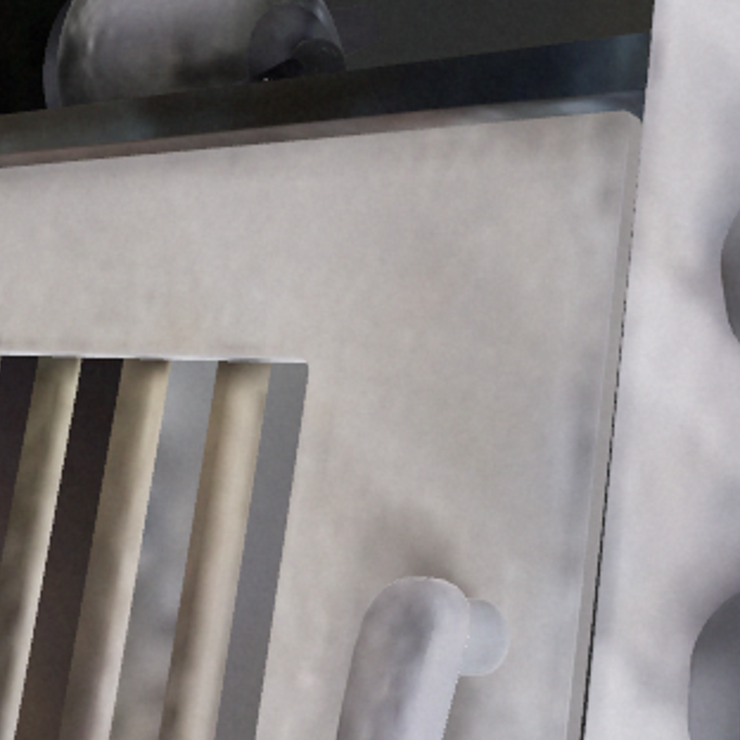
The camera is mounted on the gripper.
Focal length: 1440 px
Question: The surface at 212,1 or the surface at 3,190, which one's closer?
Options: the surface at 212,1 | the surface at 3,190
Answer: the surface at 3,190

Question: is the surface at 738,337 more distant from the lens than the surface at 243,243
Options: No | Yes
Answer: No

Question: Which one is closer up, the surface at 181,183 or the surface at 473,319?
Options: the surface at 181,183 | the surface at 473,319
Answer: the surface at 473,319

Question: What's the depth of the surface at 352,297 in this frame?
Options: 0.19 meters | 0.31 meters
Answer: 0.31 meters

